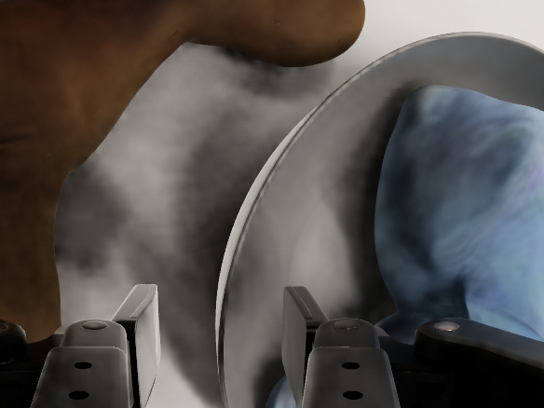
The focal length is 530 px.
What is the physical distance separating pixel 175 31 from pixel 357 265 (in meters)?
0.114

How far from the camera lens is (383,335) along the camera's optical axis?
110 mm

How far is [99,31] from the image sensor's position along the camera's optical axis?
13.1 cm

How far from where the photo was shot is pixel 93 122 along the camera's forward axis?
134mm

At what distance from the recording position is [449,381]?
91 mm

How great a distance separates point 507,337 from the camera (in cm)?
8.7

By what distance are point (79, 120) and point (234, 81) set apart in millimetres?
73

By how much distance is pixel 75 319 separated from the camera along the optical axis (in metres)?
0.178

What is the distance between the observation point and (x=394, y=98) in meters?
0.185

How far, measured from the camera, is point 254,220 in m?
0.173

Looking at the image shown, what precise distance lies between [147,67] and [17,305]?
0.079 metres

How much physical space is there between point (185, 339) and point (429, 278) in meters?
0.091

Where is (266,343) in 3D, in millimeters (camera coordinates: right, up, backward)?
(-1, -51, -189)

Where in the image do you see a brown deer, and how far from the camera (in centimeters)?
(32, 89), 12.1 centimeters

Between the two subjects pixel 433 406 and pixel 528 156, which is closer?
pixel 433 406

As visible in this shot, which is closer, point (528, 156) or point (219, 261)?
point (528, 156)

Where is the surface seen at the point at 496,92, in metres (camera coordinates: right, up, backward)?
(0.086, 0.040, -0.185)
